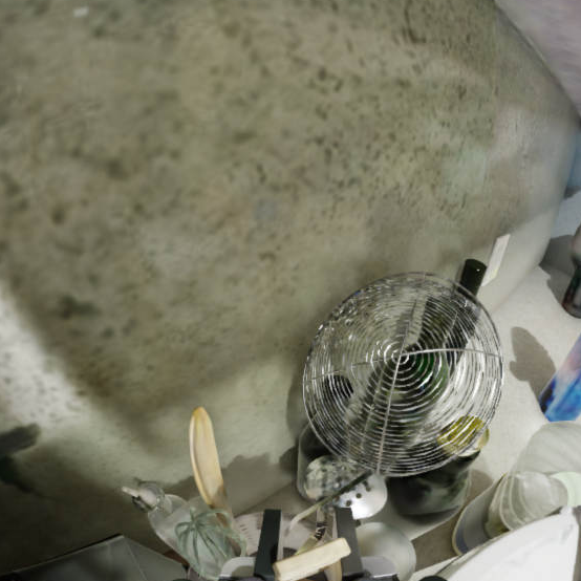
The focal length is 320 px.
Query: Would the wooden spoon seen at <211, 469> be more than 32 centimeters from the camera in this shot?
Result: no
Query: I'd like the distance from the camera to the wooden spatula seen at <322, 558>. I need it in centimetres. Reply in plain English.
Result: In this image, the depth of the wooden spatula seen at <322, 558> is roughly 7.3 centimeters.
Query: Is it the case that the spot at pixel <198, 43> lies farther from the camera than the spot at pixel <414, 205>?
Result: no
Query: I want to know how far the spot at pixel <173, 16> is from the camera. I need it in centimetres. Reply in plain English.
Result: Looking through the camera, the spot at pixel <173, 16> is about 8.8 centimeters away.
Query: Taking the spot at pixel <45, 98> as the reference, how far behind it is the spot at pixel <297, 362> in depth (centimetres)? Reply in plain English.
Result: With the spot at pixel <45, 98> set to zero depth, the spot at pixel <297, 362> sits at 17.1 centimeters.
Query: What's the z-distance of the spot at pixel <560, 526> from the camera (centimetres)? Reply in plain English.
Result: The spot at pixel <560, 526> lies at roughly 10.8 centimeters from the camera.
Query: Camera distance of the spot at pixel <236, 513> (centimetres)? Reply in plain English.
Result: The depth of the spot at pixel <236, 513> is 33.3 centimeters.
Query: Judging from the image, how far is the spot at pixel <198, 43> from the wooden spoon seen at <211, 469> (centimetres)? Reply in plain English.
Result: distance from the spot at pixel <198, 43> to the wooden spoon seen at <211, 469> is roughly 24.7 centimeters
